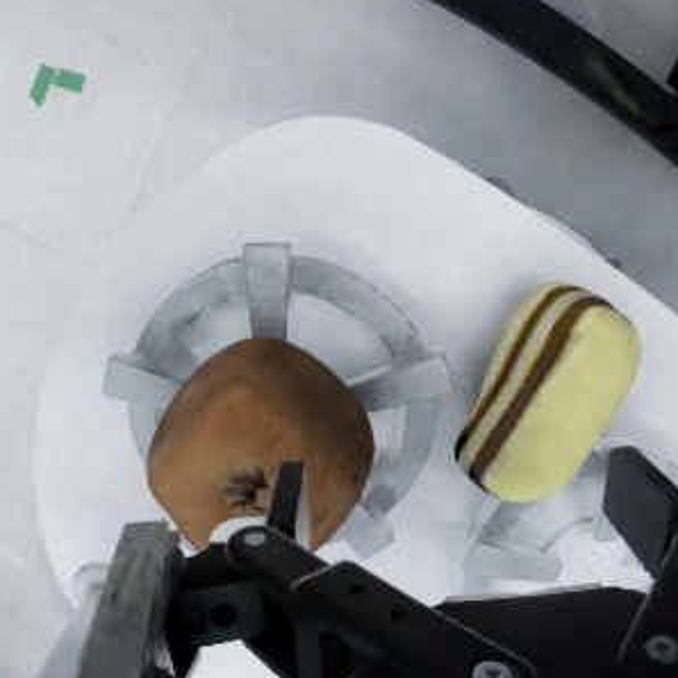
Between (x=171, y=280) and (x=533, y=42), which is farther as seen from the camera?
(x=533, y=42)

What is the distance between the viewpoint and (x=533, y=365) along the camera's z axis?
20.0cm

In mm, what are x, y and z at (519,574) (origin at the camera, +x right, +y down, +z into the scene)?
(81, 105, 237)

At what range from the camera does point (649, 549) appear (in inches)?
4.90

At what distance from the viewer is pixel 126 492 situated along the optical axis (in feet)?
0.841

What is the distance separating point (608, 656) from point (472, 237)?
7.16 inches

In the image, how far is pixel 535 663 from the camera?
7.3 centimetres

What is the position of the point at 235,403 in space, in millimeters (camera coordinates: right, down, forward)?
(-30, 19, 168)

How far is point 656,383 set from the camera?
0.244 meters

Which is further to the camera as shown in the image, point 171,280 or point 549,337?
point 171,280

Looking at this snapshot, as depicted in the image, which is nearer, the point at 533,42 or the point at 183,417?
the point at 183,417

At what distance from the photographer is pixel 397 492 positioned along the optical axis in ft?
0.795

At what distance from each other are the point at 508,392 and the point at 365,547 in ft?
0.290

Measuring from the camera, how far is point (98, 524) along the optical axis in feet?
0.855

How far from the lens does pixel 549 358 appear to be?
0.641 ft

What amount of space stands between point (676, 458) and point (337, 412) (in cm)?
18.7

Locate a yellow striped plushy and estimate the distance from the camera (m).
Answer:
[540,417], 0.196 m

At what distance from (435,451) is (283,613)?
15.1cm
